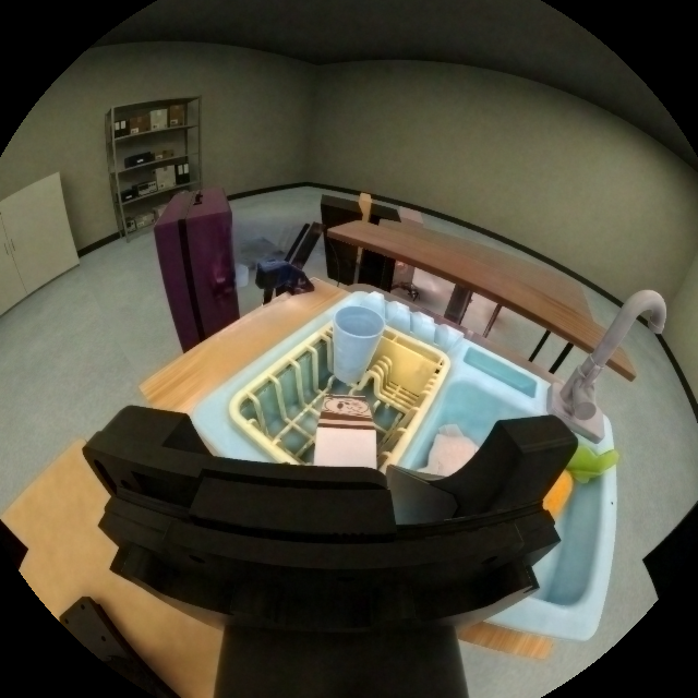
Is the distance from the camera to the blue clamp at [268, 278] smaller than the distance from the camera to the gray toy faucet spout at [626, 320]? Return a boolean. -> false
Find the distance between the gray toy faucet knob at [581, 401] and the camera. (in centimeters) Digits only. -> 18.3
i need the depth for the blue cup at [363, 338]
(in centimeters) Digits only. -> 23.0
What is the depth value of the spot at pixel [496, 405]? (in centimeters) Digits only. -> 25.3
I'd like the distance from the camera to the spot at pixel [299, 333]. (in centimeters) Digits only. -> 28.5
Depth of the yellow dish rack at [414, 375] from the viewer? (in centimeters) Digits only. -> 27.7
nearer the camera? the spot at pixel [347, 531] or the spot at pixel [565, 516] -> spot at pixel [347, 531]
